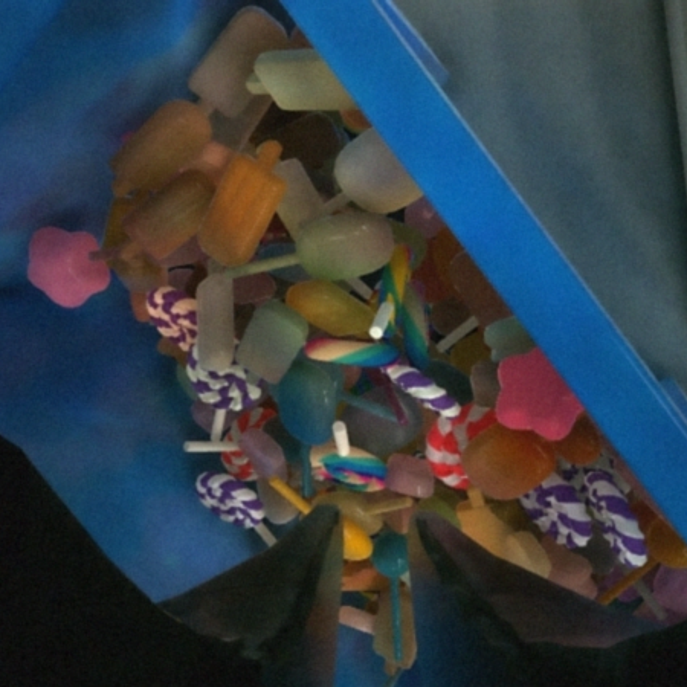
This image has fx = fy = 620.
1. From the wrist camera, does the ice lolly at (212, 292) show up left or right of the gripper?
left
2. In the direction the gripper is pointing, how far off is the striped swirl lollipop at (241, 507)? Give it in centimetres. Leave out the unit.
4.9
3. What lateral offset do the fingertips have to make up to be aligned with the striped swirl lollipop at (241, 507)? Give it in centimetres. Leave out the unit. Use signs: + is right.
-4.1
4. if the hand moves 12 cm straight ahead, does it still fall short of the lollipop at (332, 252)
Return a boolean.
false
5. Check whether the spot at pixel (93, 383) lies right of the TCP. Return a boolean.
false
